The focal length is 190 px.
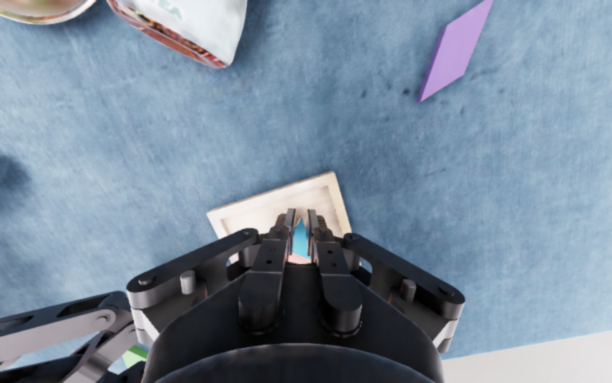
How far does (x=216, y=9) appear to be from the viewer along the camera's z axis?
0.304ft

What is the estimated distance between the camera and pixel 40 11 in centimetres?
12.7

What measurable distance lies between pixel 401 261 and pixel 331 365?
3.12 inches

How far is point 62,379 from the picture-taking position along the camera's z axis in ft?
0.322

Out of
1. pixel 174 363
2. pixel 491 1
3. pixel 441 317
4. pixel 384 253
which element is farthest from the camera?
pixel 491 1

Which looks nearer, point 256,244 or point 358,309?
point 358,309

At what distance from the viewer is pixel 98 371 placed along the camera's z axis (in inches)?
4.06

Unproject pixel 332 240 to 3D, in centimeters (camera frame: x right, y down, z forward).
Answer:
(1.5, 2.8, 10.6)

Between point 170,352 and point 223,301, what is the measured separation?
1.8cm

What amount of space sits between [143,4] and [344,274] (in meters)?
0.143

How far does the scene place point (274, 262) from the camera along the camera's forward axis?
0.076 meters

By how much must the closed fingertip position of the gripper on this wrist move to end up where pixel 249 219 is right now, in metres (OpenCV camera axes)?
(-0.049, -0.001, 0.017)

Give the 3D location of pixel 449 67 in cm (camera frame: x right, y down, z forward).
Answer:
(10.6, -9.1, 13.6)

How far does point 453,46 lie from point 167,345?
0.721 ft

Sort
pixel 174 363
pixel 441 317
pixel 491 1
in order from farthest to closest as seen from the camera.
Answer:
pixel 491 1
pixel 441 317
pixel 174 363

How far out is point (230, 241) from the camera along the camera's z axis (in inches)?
3.88

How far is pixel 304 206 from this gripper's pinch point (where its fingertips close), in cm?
1.9

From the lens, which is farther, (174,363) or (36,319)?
(36,319)

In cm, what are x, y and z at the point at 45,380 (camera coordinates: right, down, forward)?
(-13.8, 10.0, 9.8)

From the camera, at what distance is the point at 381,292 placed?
9.1cm

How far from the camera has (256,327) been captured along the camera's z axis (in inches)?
2.12

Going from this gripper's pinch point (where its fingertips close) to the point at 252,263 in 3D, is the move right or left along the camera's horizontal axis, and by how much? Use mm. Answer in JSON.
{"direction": "left", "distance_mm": 27}

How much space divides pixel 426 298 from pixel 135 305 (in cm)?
10.8

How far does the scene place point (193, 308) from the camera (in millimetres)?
61

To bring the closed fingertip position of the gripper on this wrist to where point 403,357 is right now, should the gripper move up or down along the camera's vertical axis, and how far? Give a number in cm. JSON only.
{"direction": "down", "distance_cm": 1.9}

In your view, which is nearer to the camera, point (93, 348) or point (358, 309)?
point (358, 309)
